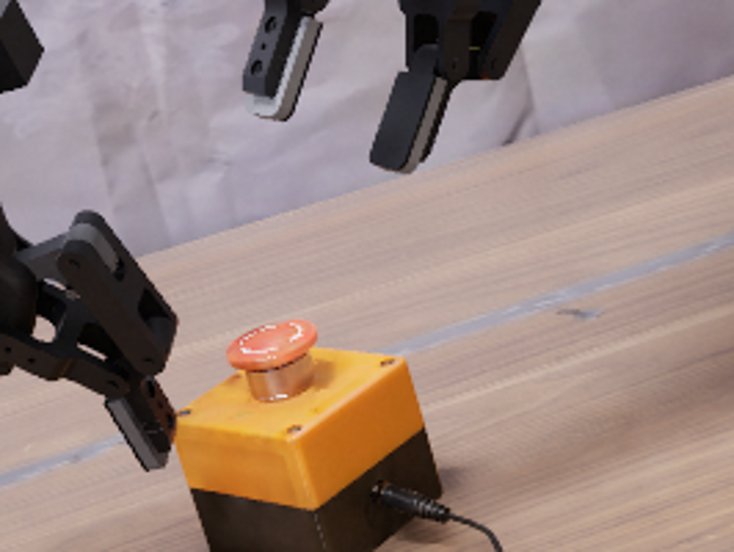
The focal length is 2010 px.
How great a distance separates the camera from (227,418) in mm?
815

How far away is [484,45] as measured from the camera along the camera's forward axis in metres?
0.758

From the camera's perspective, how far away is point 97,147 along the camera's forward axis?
121.3 centimetres

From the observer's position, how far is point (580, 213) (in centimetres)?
111.3

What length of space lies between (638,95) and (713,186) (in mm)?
182

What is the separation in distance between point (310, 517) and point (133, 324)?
0.131 meters

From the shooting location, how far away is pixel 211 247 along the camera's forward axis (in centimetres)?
123.0

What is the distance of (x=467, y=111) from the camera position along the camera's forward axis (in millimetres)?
1252

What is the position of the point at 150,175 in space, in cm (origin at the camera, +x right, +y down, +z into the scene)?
(-13.2, -6.2, 123.2)

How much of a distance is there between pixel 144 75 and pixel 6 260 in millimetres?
516

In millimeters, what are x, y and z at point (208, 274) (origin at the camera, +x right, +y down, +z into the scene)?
(-93, -1, 1184)

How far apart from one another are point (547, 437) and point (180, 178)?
0.435 m

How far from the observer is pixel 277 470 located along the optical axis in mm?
795

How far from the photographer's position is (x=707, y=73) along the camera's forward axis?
1272 millimetres

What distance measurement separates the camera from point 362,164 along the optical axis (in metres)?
1.252

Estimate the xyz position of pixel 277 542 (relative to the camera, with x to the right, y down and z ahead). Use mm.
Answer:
(-36, 107, 816)
